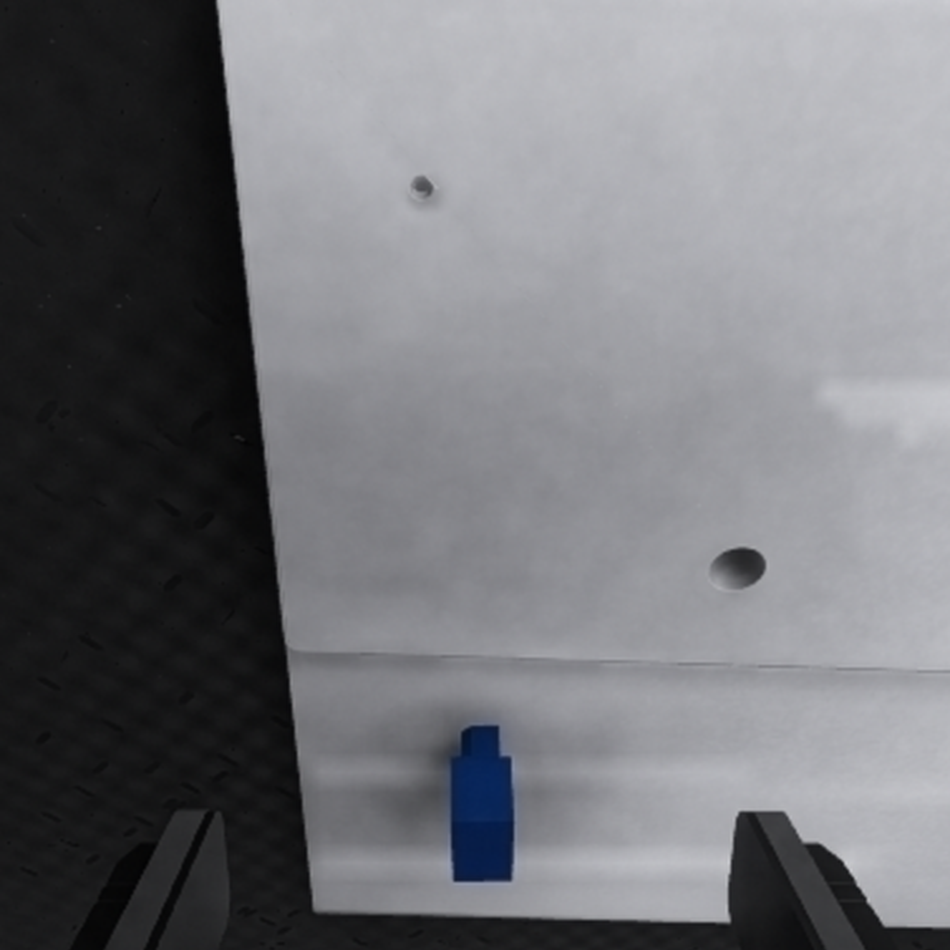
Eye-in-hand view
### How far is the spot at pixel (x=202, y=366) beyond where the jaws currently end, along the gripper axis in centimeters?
1.5 centimeters

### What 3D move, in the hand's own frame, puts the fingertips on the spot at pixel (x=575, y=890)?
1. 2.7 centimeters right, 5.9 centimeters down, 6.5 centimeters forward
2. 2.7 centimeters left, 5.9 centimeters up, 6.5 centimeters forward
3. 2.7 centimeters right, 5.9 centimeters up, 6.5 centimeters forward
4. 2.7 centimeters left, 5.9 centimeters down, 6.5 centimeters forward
1

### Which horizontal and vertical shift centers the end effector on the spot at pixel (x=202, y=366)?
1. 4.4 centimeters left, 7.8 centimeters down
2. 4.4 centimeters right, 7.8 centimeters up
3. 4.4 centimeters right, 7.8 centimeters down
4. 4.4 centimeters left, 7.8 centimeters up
4

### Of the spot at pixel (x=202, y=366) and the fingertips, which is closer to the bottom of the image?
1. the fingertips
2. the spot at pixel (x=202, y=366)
1

